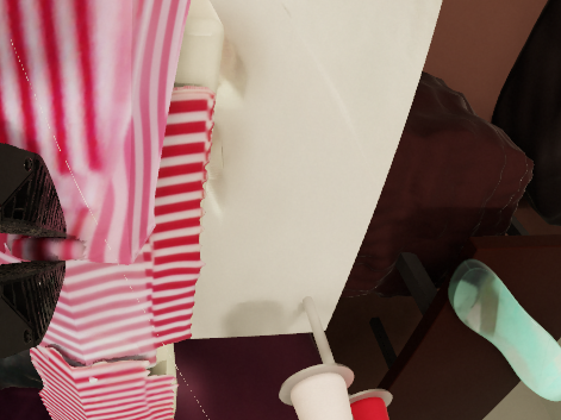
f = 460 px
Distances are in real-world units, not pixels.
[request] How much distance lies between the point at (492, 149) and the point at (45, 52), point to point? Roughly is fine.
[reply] Approx. 100 centimeters.
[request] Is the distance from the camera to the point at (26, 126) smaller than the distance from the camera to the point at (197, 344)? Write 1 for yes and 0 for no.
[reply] 1
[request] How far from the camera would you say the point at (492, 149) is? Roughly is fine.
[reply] Approx. 96 centimeters.
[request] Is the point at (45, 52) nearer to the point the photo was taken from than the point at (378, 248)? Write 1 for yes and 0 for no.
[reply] 1
